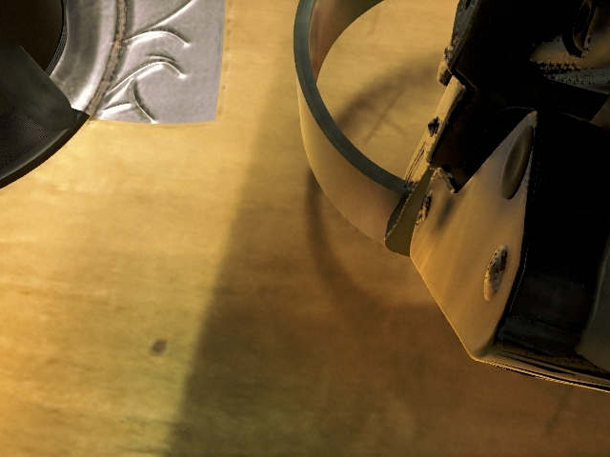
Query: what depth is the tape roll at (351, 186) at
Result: Approximately 17.7cm.
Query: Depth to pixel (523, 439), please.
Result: Roughly 18.5cm from the viewpoint.
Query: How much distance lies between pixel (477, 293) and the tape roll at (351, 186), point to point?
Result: Straight line: 10.0cm.
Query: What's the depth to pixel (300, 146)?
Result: 22.7cm from the camera.
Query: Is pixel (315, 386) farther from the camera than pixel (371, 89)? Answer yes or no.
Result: No.
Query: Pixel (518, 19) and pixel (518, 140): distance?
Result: Around 2.9cm, point to point.
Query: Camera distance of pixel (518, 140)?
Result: Roughly 7.7cm.
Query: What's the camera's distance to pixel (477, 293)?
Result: 7.8cm from the camera.
